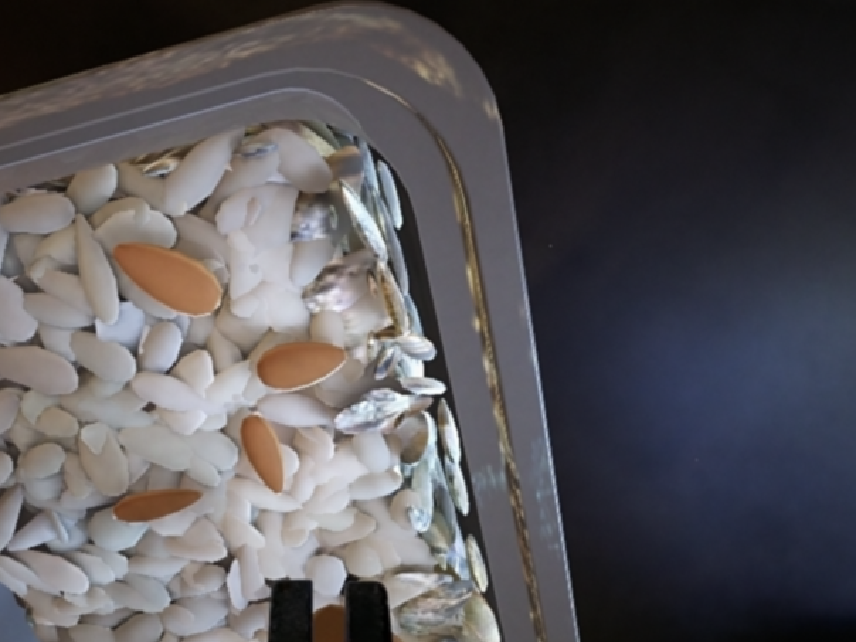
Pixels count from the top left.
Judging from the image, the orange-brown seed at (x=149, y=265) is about 0.7 inches long.
